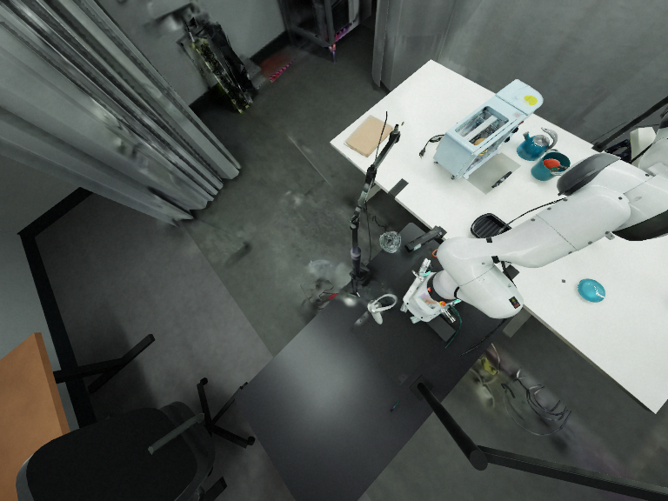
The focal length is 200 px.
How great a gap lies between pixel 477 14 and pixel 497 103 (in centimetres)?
93.9

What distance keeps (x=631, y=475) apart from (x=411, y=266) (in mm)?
1937

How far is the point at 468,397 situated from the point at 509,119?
5.655 feet

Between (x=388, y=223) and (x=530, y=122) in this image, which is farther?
(x=388, y=223)

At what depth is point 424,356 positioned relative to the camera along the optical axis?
2.818 ft

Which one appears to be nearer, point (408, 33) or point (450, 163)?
point (450, 163)

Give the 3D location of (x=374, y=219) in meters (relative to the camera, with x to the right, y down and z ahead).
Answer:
(0.382, -0.292, 1.905)

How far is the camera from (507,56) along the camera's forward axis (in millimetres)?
1343

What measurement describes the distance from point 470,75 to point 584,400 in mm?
2467

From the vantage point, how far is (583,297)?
860 millimetres

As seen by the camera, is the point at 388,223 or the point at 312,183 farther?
the point at 312,183

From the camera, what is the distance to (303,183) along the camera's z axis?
212.1cm

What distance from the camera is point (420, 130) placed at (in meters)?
1.21

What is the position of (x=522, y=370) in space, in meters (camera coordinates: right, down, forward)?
(1.341, 0.852, 1.435)

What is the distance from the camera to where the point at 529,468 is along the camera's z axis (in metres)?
0.43

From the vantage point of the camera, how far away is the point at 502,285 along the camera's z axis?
0.52m

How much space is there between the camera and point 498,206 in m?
1.02
